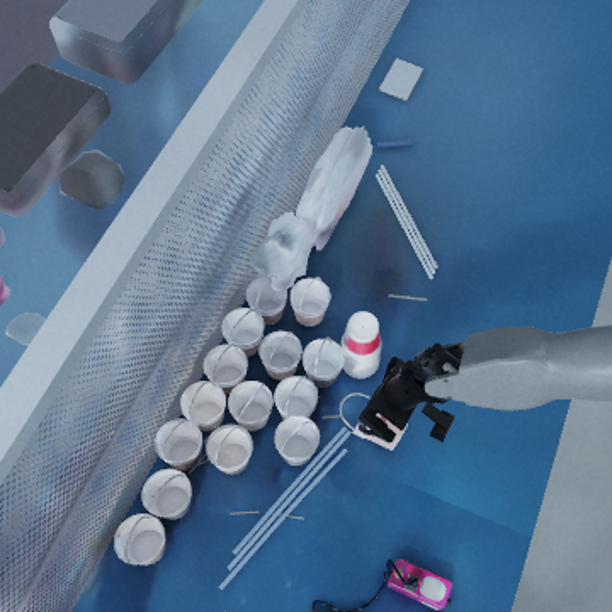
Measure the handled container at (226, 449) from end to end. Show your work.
Physical size: about 8.0 cm
Edges: (214, 431), (248, 465)
Size in the image = sqrt((248 - 214)^2 + (465 - 431)^2) = 48 px
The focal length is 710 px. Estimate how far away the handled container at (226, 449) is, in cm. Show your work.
Distance from the camera = focal length * physical size / size in the image = 710 * 8.0 / 48 = 118.3 cm
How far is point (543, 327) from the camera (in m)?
1.425
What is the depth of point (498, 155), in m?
1.620
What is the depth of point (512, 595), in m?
1.178
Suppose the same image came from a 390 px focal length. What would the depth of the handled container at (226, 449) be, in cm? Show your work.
Distance from the camera = focal length * physical size / size in the image = 390 * 8.0 / 48 = 65.0 cm
